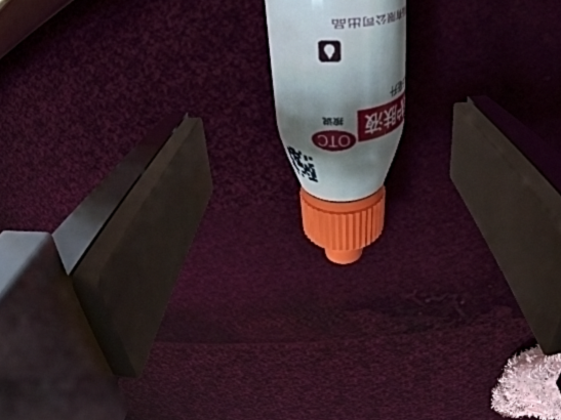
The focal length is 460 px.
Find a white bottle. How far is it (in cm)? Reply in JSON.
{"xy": [313, 29], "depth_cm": 7.7}
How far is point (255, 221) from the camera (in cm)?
13.2
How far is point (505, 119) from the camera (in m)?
0.067
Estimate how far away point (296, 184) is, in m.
0.125
